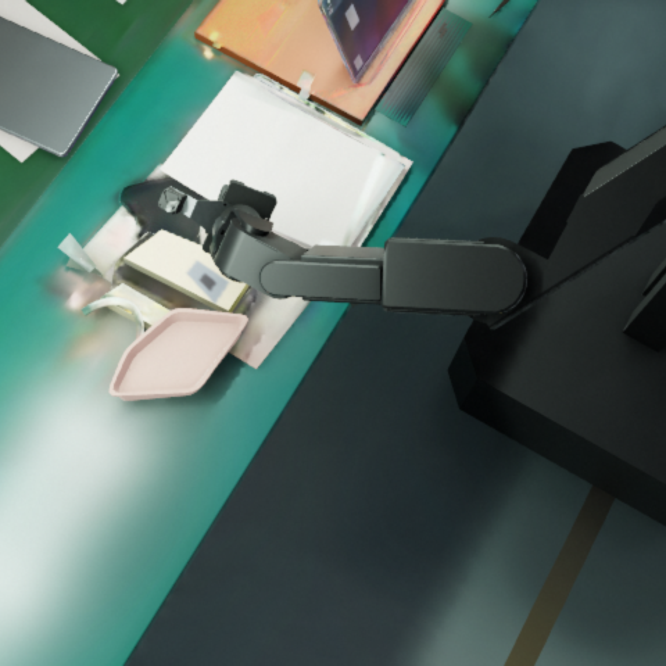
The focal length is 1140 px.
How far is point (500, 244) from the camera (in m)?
1.317
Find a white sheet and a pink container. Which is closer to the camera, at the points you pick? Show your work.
White sheet: at (398, 157), depth ≈ 171.3 cm
Pink container: at (183, 337), depth ≈ 155.0 cm
Comparison: 155.0 < 171.3
Closer to the camera: pink container
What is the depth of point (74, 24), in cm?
175.3
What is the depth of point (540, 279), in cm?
131.0
